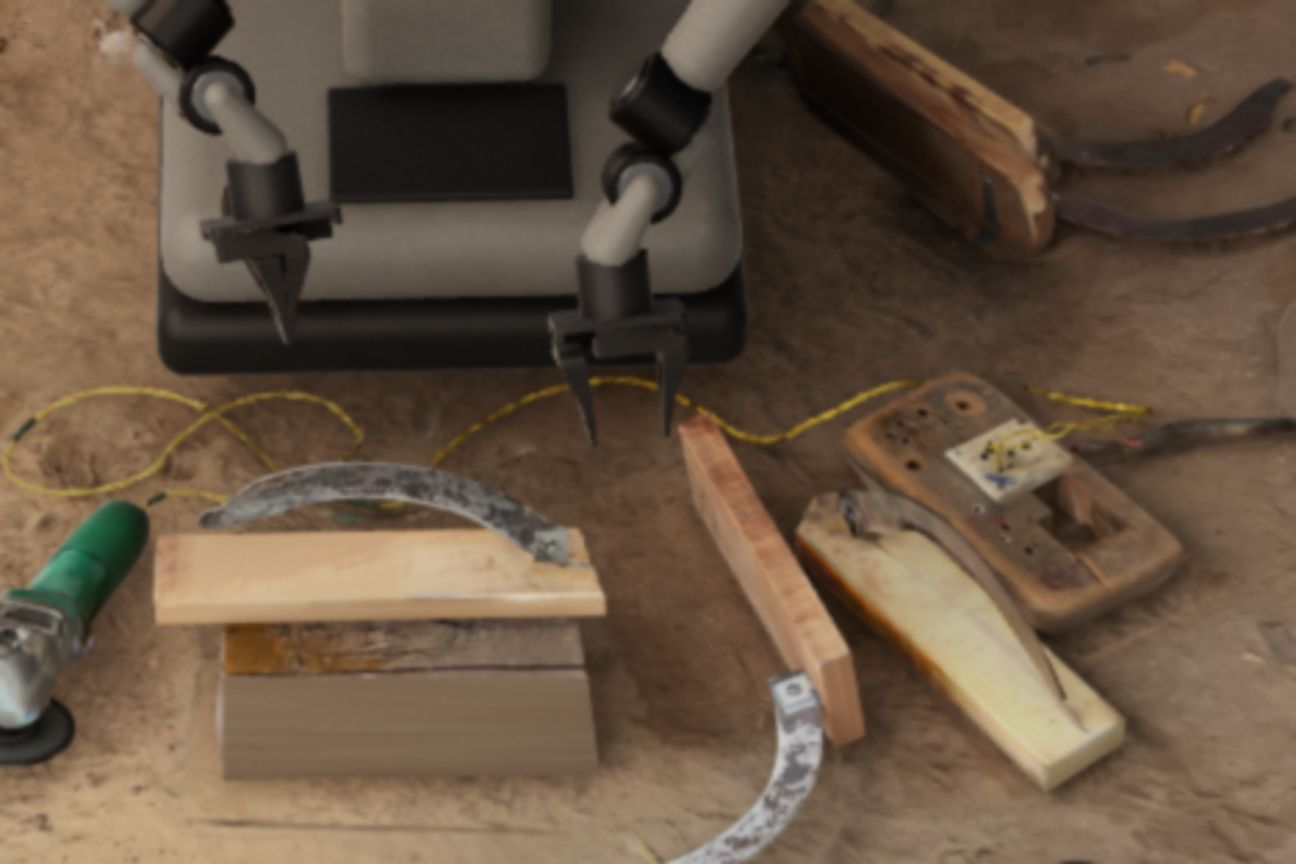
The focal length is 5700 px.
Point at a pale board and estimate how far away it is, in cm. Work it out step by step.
Position in the image: (339, 566)
Opposite edges: (155, 545), (581, 537)
Span in pixels = sqrt((581 - 155)^2 + (545 - 537)^2) = 426 px
True span: about 33.3 cm
Distance = focal length * true span / span in pixels = 5700 * 33.3 / 426 = 445.6 cm
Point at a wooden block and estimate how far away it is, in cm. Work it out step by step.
Position in the image: (474, 724)
Opposite edges: (216, 701), (589, 694)
Span in pixels = sqrt((589 - 216)^2 + (701 - 694)^2) = 373 px
True span: about 28.8 cm
Distance = focal length * true span / span in pixels = 5700 * 28.8 / 373 = 440.1 cm
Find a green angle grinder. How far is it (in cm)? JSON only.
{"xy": [29, 630], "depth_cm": 443.7}
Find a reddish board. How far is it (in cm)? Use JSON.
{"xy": [715, 483], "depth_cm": 455.0}
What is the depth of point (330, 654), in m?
4.404
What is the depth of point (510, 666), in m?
4.390
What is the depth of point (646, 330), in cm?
436.2
